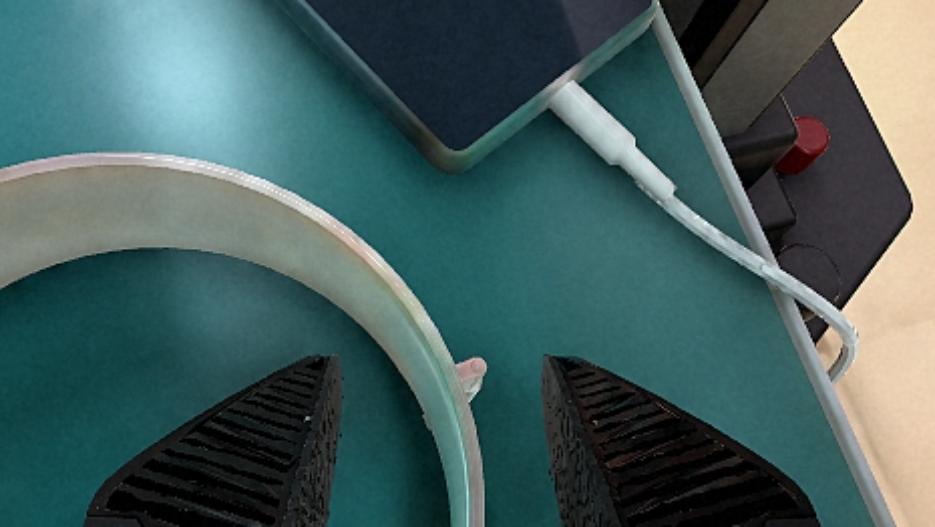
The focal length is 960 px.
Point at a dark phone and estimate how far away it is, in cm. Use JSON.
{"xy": [505, 21], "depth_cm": 23.1}
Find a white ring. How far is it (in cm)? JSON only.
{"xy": [157, 196], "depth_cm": 18.0}
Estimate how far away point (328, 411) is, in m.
0.15
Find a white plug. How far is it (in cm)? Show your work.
Pixel: (594, 115)
Opposite edges: (559, 92), (669, 195)
Size in the image = √((669 − 559)² + (195 − 92)²) = 151 px
True size ≈ 3.5 cm
Distance from the camera = focal length × true size / size in the image = 960 × 3.5 / 151 = 22.3 cm
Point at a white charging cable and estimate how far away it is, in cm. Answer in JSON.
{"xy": [690, 218], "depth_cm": 22.6}
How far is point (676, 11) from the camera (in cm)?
54.2
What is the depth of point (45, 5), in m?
0.23
